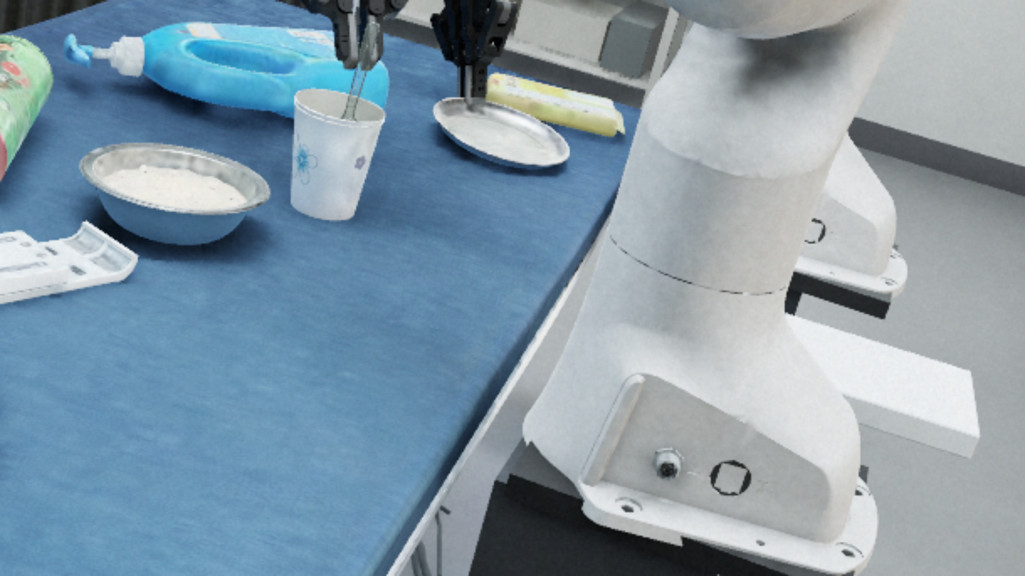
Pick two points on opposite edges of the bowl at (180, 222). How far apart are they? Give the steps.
Actual size ≈ 11.5 cm
Edge pixels: (86, 177), (249, 209)
Apparent size = √((249 − 86)² + (209 − 177)²) = 166 px
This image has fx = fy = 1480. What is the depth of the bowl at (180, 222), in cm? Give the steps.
Distance = focal length × actual size ÷ apparent size = 1480 × 11.5 ÷ 166 = 102.5 cm
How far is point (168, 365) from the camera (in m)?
0.901
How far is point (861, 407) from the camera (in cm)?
105.8
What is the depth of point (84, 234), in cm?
101.4
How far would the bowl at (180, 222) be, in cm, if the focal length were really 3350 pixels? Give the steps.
Distance = focal length × actual size ÷ apparent size = 3350 × 11.5 ÷ 166 = 232.1 cm
